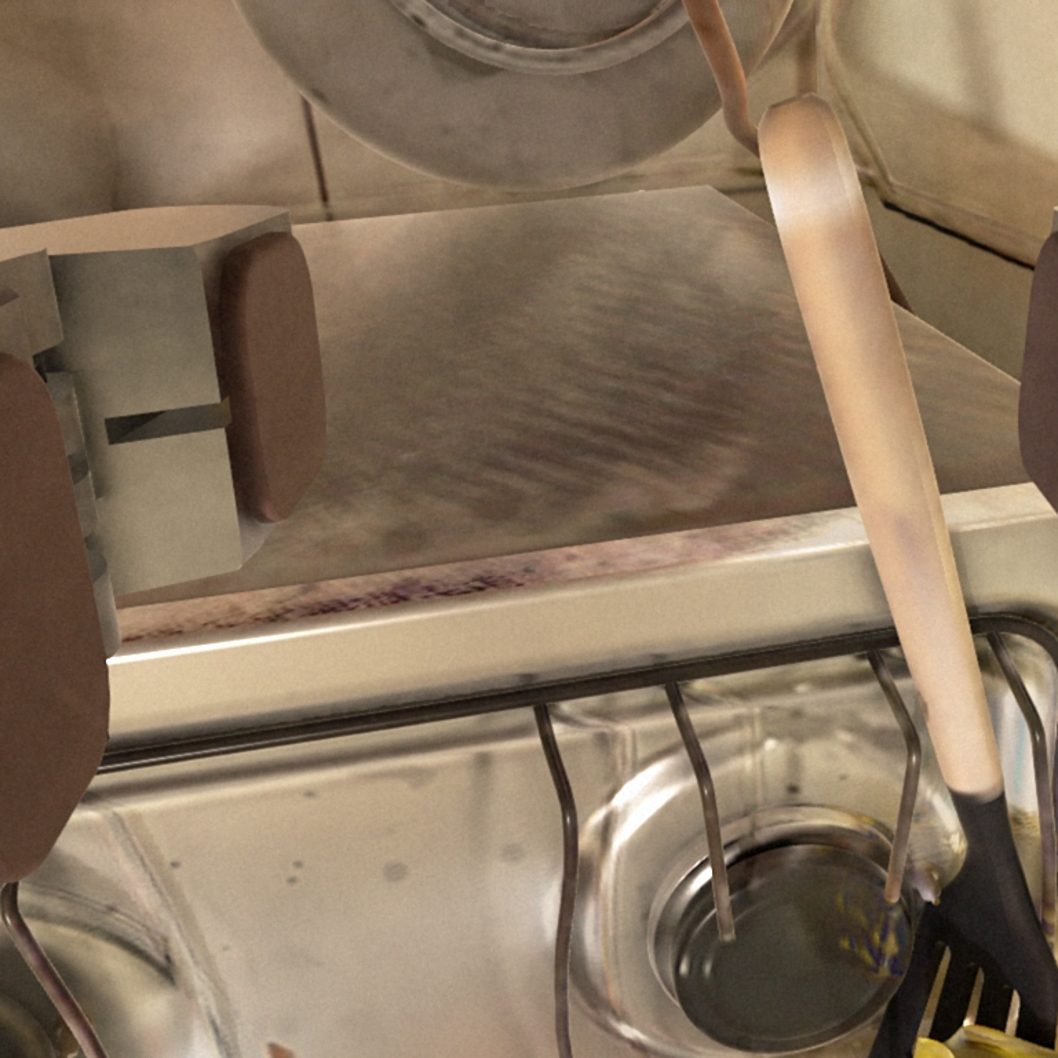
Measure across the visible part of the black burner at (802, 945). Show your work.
True span ≈ 7.0 cm
Edges: (673, 988), (909, 910)
Apparent span = √((909 − 673)² + (988 − 910)²) = 249 px
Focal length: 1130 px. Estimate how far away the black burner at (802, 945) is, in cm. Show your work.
Depth = focal length × true span / apparent span = 1130 × 7.0 / 249 = 31.8 cm
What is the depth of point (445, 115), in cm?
61.0
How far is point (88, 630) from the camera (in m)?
0.08
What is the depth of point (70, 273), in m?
0.10
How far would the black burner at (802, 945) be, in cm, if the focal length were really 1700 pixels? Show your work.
Depth = focal length × true span / apparent span = 1700 × 7.0 / 249 = 47.8 cm
